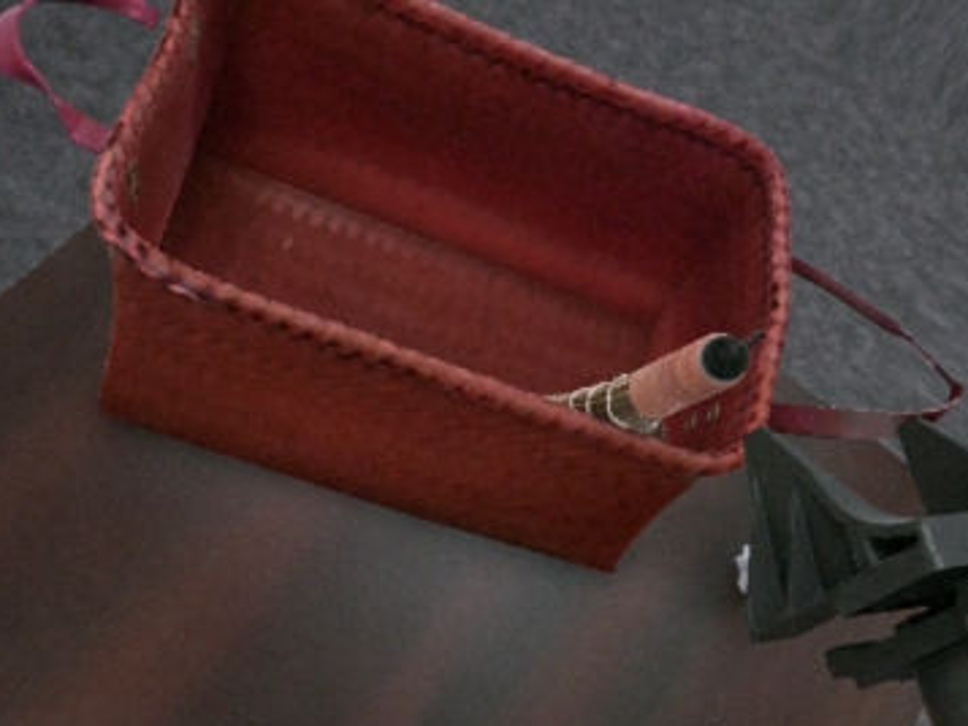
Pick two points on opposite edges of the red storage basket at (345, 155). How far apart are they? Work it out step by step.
True span ~ 28.8 cm
Opposite edges: (379, 505), (530, 43)
Apparent span = sqrt((530 - 379)**2 + (505 - 43)**2) = 486 px
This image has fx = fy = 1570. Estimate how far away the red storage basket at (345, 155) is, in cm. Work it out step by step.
Depth = focal length * true span / apparent span = 1570 * 28.8 / 486 = 93.0 cm
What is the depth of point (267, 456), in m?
0.91
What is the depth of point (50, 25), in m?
1.95
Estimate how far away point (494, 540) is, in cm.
96.3
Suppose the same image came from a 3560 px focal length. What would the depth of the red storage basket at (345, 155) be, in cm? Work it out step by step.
Depth = focal length * true span / apparent span = 3560 * 28.8 / 486 = 211.0 cm
